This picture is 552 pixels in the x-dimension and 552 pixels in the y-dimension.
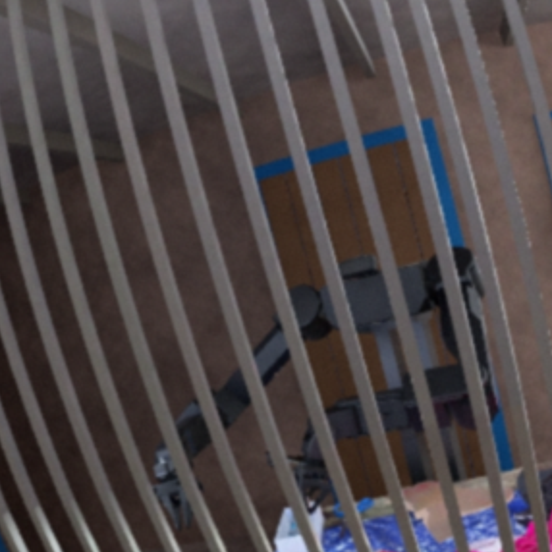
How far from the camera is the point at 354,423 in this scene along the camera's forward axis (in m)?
1.232

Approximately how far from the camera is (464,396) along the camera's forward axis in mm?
1108

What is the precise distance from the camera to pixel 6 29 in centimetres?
181.5

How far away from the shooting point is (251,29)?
8.102 ft

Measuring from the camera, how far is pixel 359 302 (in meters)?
1.506

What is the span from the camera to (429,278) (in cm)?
142.2

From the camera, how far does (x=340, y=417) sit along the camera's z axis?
122.8 cm

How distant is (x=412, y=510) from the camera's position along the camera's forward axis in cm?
129.4

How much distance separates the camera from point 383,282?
1474 millimetres
